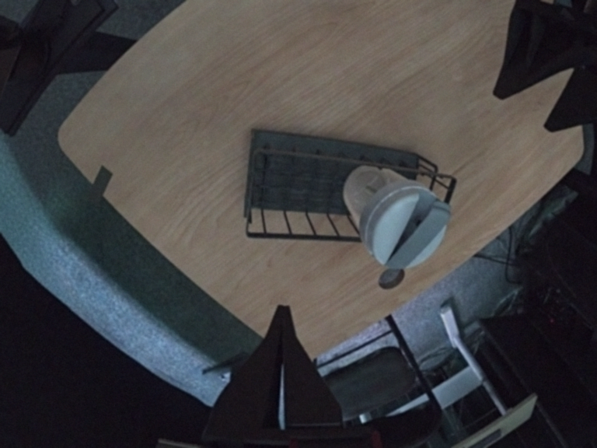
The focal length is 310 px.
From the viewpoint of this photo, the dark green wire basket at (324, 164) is 366 mm away.
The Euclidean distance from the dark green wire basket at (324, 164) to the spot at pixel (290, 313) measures 245 mm.
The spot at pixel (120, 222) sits 992 mm from the camera.
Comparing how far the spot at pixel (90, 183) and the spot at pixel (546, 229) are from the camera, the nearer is the spot at pixel (90, 183).
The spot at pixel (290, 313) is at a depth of 155 mm.
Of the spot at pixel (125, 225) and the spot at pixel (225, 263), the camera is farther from the spot at pixel (125, 225).
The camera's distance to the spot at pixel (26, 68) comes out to 203 mm.
